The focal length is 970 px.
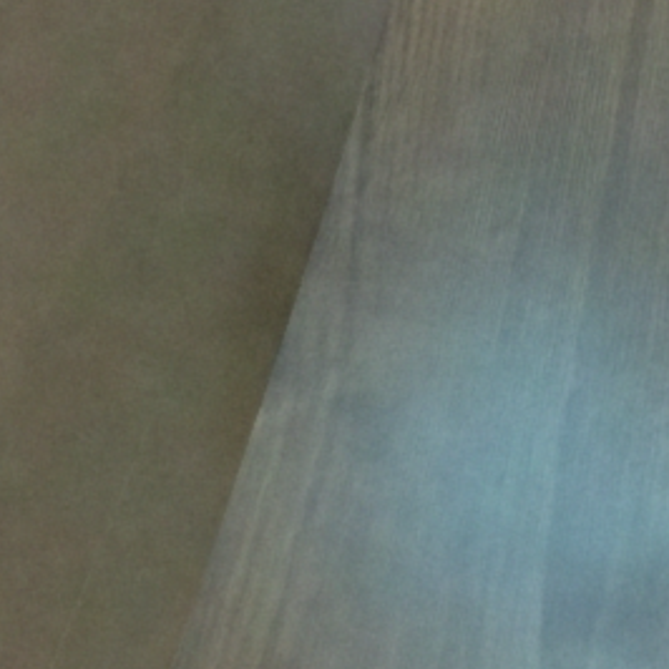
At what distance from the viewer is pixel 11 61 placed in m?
0.337

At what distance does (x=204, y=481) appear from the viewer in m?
0.467

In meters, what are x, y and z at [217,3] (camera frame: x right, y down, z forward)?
(-0.046, -0.137, 0.450)

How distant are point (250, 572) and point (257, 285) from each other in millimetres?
141

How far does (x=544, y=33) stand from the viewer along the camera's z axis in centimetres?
60.3

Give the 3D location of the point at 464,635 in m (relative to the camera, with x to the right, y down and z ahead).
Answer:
(0.057, 0.135, 0.423)

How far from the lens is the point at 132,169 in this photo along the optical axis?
1.309 ft

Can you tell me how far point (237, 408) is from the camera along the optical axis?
49.2 centimetres

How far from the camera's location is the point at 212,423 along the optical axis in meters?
0.470

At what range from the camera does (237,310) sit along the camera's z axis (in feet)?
1.591

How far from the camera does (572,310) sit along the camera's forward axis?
497 millimetres

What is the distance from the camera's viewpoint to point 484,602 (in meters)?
0.428

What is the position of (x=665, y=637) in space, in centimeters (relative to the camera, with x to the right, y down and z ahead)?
(14.3, 13.2, 39.7)
